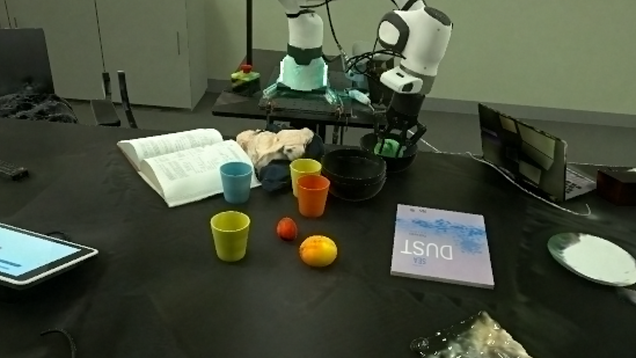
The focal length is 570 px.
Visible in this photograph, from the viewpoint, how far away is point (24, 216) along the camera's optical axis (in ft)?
4.241

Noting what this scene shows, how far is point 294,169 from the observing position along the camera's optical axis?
4.523ft

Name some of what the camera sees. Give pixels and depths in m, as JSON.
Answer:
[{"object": "tablet", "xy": [8, 262], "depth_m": 1.039}, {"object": "white plate", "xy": [580, 257], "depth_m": 1.243}, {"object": "open white book", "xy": [189, 176], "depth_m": 1.413}, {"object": "black bowl", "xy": [352, 176], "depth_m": 1.494}, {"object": "open laptop", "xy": [519, 152], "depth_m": 1.512}, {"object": "yellow cup", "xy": [297, 167], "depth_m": 1.434}]

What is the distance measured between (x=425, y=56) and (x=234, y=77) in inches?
35.14

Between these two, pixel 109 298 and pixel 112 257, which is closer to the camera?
pixel 109 298

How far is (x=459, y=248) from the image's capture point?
1.240 m

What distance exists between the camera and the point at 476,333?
1.001 meters

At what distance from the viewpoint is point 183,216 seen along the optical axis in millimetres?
1325

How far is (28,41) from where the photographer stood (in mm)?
1952

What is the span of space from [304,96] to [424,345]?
3.880 feet

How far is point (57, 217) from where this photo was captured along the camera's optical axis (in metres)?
1.295

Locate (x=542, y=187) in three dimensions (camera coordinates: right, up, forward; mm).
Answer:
(613, -22, 1505)

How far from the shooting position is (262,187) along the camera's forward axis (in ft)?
4.813

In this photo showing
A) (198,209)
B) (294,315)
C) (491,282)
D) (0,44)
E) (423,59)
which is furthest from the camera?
(0,44)

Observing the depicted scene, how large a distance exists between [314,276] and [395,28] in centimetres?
58.1

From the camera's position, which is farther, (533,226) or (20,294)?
(533,226)

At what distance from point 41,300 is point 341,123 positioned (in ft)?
3.442

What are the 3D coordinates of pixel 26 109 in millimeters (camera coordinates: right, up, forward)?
(-931, 221, 1896)
